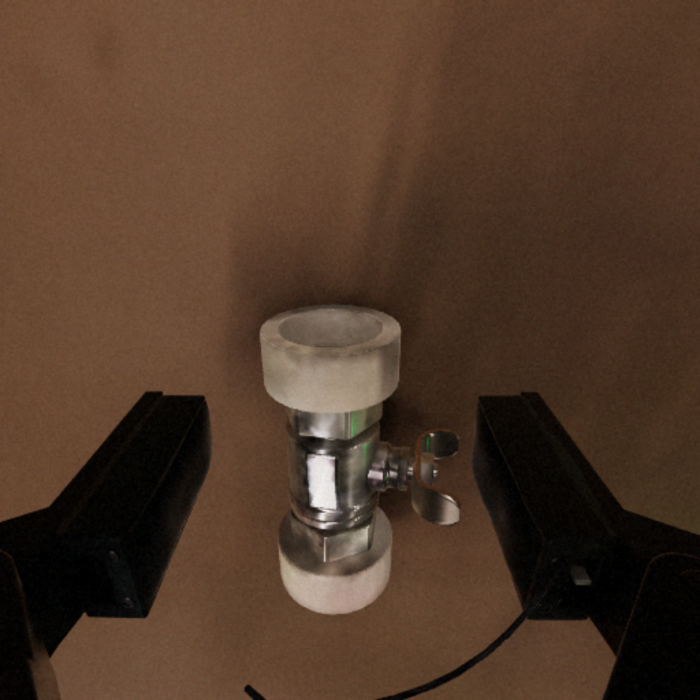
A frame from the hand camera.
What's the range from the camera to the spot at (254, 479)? 0.198 m
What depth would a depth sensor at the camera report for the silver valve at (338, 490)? 0.152 m
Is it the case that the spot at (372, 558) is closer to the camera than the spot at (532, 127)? No
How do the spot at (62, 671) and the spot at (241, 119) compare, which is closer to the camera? The spot at (241, 119)
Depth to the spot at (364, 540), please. 0.167 m
